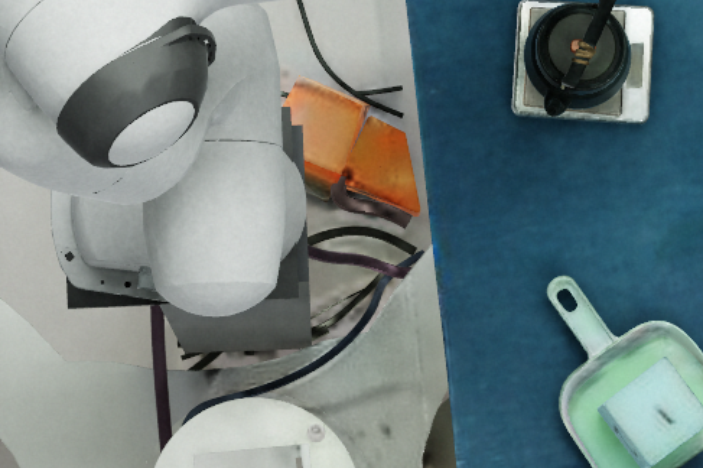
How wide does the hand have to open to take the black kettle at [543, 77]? Approximately 0.10 m
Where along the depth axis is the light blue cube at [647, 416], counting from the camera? Approximately 2.73 m
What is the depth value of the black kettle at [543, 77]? Approximately 2.77 m
